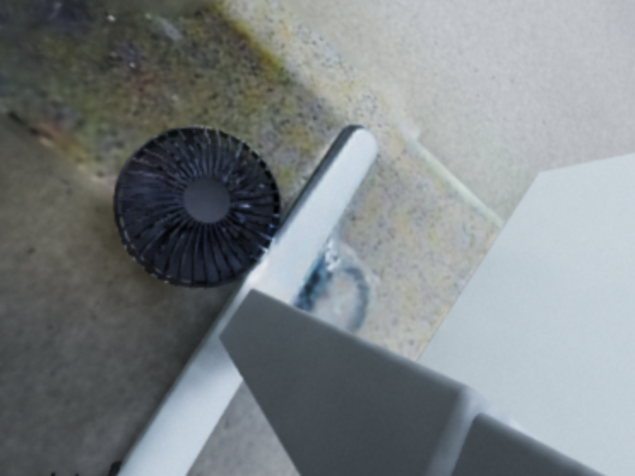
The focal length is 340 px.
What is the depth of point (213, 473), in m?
0.451
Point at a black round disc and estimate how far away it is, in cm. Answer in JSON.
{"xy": [213, 206], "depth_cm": 40.9}
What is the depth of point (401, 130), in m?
0.626
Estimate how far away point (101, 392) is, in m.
0.424
